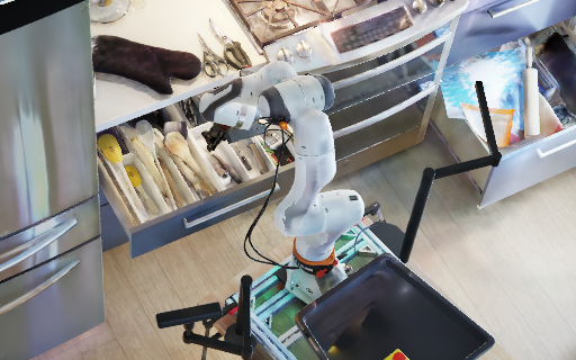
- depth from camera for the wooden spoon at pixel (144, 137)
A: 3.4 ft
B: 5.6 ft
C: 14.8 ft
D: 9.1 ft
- C
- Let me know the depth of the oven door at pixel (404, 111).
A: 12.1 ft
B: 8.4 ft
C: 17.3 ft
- C
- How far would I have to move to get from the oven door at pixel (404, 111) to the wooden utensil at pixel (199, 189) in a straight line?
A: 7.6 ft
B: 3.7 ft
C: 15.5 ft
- B
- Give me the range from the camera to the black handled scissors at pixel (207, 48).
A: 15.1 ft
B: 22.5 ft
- A
